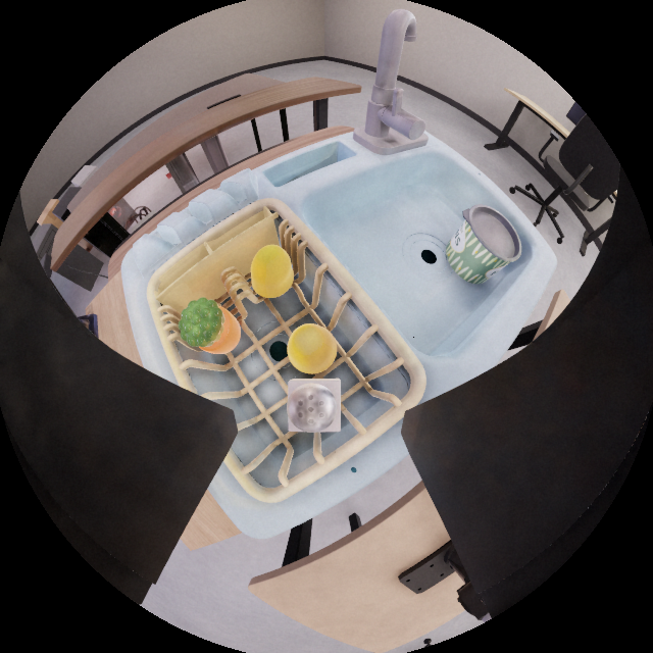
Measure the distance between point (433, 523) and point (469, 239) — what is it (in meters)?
0.346

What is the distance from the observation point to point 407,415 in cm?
7.9

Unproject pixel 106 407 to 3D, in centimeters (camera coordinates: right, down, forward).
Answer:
(-3.9, 1.4, 2.6)

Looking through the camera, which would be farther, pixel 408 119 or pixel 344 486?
pixel 408 119

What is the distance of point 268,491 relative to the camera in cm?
10.8

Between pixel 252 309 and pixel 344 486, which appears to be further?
pixel 252 309

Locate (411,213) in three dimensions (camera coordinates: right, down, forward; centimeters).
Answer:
(9.8, -13.0, 23.2)

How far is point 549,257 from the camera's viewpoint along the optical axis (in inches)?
6.39

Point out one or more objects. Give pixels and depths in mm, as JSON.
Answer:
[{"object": "yellow toy food", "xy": [321, 346], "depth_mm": 149}, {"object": "gray faucet spout", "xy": [383, 89], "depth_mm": 127}, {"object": "salt shaker", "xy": [314, 402], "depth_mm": 100}, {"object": "toy vegetable", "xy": [206, 323], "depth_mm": 126}, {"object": "yellow dish rack", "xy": [208, 257], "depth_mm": 147}]

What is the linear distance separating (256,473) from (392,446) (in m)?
0.088

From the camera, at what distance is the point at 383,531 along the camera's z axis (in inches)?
8.16

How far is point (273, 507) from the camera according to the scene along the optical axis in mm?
110

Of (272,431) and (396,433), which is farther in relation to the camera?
(272,431)

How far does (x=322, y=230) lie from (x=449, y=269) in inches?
5.40

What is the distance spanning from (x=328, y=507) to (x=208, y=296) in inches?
6.99

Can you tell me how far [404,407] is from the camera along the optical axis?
0.391 ft

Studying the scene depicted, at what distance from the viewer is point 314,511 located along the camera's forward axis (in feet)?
0.361

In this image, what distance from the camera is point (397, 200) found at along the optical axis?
236 mm
